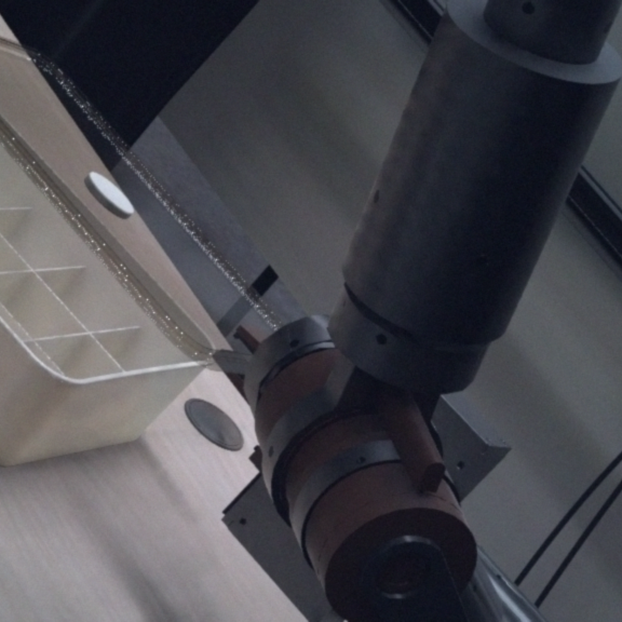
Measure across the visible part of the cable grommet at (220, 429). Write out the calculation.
Physical size ≈ 4.9 cm
Endpoints: (187, 400), (241, 448)
Size in pixels = sqrt((241 - 187)^2 + (448 - 400)^2) = 72 px
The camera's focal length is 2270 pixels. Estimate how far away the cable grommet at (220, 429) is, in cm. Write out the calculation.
Distance = focal length * physical size / size in pixels = 2270 * 4.9 / 72 = 154.5 cm
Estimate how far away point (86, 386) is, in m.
1.323
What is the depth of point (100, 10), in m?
2.882
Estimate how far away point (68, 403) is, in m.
1.326
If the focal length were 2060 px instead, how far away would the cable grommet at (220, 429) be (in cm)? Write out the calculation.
Distance = focal length * physical size / size in pixels = 2060 * 4.9 / 72 = 140.2 cm
